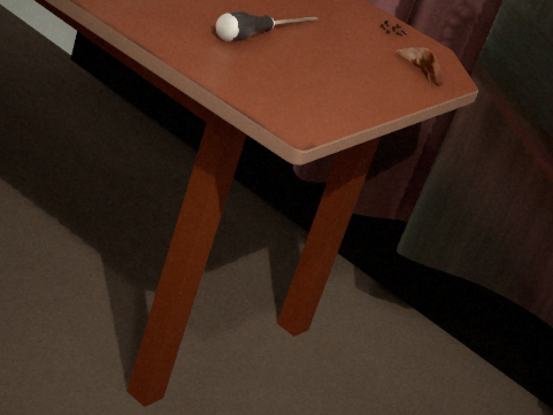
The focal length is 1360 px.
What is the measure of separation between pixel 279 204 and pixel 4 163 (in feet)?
1.480

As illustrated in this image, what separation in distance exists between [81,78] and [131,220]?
446 millimetres

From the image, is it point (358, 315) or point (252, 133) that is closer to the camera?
point (252, 133)

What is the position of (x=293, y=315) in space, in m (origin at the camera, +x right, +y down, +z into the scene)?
(0.025, 0.155, 1.954)

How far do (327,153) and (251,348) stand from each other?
53.1cm

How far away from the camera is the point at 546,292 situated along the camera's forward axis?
6.101 ft

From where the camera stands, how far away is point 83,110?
7.705 feet

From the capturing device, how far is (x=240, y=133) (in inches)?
61.26

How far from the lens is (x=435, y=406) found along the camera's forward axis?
191.8cm

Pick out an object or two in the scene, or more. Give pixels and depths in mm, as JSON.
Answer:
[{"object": "black handled screwdriver", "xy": [237, 32], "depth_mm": 1571}, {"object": "curved brown scrap", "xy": [430, 64], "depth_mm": 1666}]

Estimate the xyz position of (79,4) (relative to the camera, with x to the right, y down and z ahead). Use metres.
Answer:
(-0.225, -0.233, 1.559)

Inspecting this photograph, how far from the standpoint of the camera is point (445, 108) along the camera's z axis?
5.350 feet

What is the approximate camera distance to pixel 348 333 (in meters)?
2.009

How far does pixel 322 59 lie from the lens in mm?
1625

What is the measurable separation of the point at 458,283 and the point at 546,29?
1.594 feet

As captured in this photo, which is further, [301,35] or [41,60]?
[41,60]

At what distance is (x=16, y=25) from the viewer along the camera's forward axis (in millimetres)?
2551

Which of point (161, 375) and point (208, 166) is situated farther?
point (161, 375)
